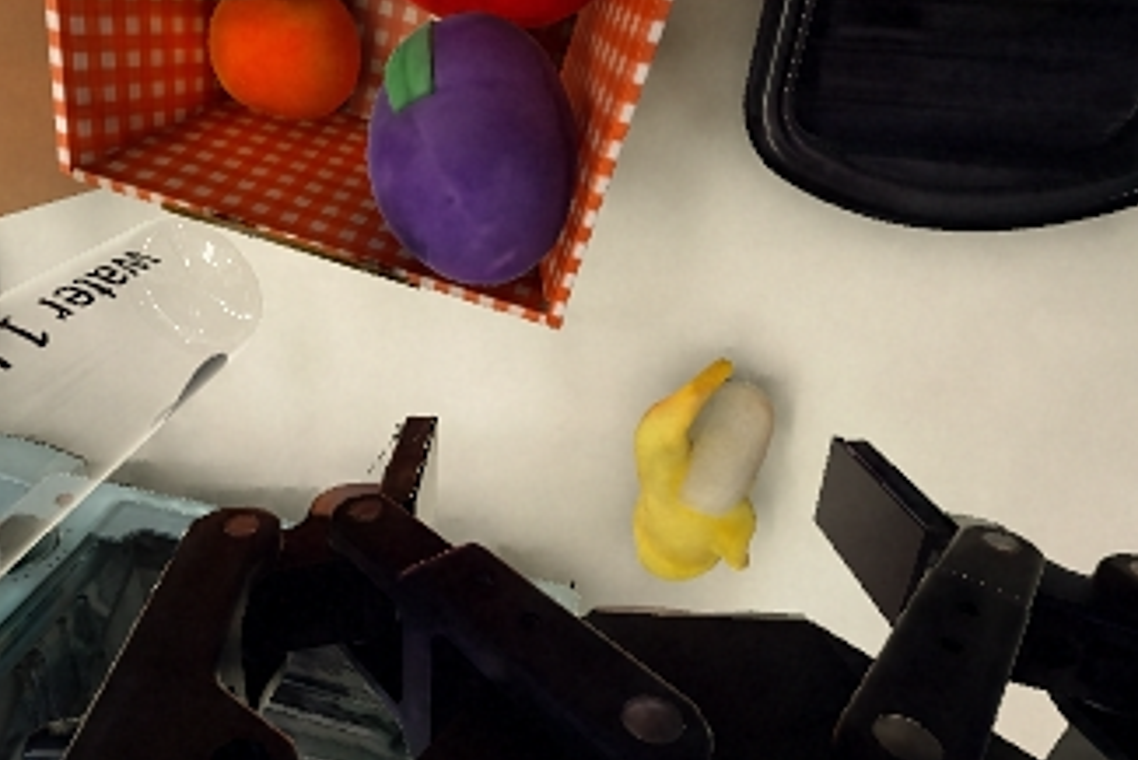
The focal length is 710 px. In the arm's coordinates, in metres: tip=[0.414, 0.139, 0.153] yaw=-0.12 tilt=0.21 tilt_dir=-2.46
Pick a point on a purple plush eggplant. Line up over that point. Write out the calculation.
Purple plush eggplant: pixel (463, 183)
Spot straight below the gripper: (630, 227)
Gap right in the picture: about -0.052 m
Gap up in the picture: about 0.044 m
Picture right, in the arm's axes = (cos(yaw), sin(yaw)) = (cos(-0.12), sin(-0.12)) = (0.993, -0.120)
Picture up, in the arm's axes = (-sin(yaw), cos(yaw)) = (0.120, 0.993)
Move = gap right * picture right + gap up * picture up = -0.052 * (0.993, -0.120) + 0.044 * (0.120, 0.993) = (-0.046, 0.050) m
Goal = tip + move = (0.414, 0.139) + (-0.046, 0.050) = (0.368, 0.189) m
Length of the move = sqrt((-0.046)^2 + 0.050^2) = 0.068 m
Lined up before the move (within 0.02 m)? 0.068 >= 0.02, so no
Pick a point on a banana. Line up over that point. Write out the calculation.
Banana: pixel (702, 520)
Spot straight below the gripper: (630, 227)
Gap right in the picture: about 0.048 m
Gap up in the picture: about -0.117 m
Picture right, in the arm's axes = (cos(yaw), sin(yaw)) = (cos(-0.12), sin(-0.12)) = (0.993, -0.120)
Picture up, in the arm's axes = (-sin(yaw), cos(yaw)) = (0.120, 0.993)
Move = gap right * picture right + gap up * picture up = 0.048 * (0.993, -0.120) + (-0.117) * (0.120, 0.993) = (0.034, -0.122) m
Goal = tip + move = (0.414, 0.139) + (0.034, -0.122) = (0.448, 0.017) m
Length of the move = sqrt(0.034^2 + (-0.122)^2) = 0.127 m
Lined up before the move (within 0.02 m)? 0.127 >= 0.02, so no
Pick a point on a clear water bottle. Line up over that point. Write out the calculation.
Clear water bottle: pixel (15, 390)
Spot straight below the gripper: (630, 227)
Gap right in the picture: about -0.189 m
Gap up in the picture: about -0.024 m
Picture right, in the arm's axes = (cos(yaw), sin(yaw)) = (cos(-0.12), sin(-0.12)) = (0.993, -0.120)
Picture up, in the arm's axes = (-sin(yaw), cos(yaw)) = (0.120, 0.993)
Move = gap right * picture right + gap up * picture up = -0.189 * (0.993, -0.120) + (-0.024) * (0.120, 0.993) = (-0.191, -0.001) m
Goal = tip + move = (0.414, 0.139) + (-0.191, -0.001) = (0.223, 0.138) m
Length of the move = sqrt((-0.191)^2 + (-0.001)^2) = 0.191 m
Lined up before the move (within 0.02 m)? 0.191 >= 0.02, so no
